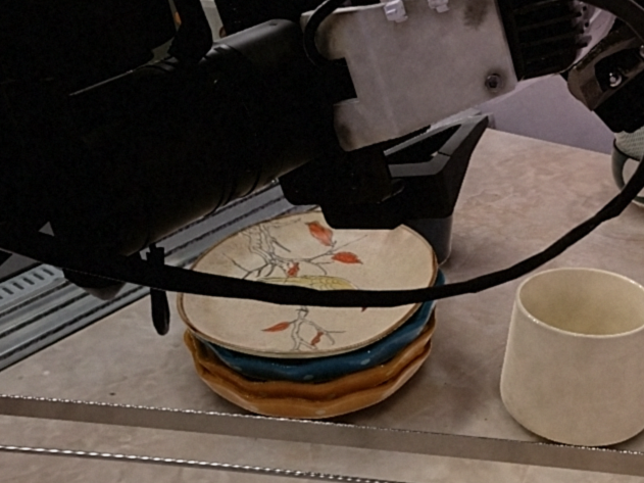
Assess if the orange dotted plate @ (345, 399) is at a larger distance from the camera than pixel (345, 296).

yes

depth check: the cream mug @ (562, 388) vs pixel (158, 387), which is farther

pixel (158, 387)

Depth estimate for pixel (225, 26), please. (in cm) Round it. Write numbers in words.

thirty-five centimetres

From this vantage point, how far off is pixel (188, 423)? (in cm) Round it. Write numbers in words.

forty-three centimetres

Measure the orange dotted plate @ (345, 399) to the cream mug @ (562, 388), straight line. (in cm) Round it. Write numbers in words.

fourteen centimetres

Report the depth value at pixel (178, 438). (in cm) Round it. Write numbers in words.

fifty-eight centimetres

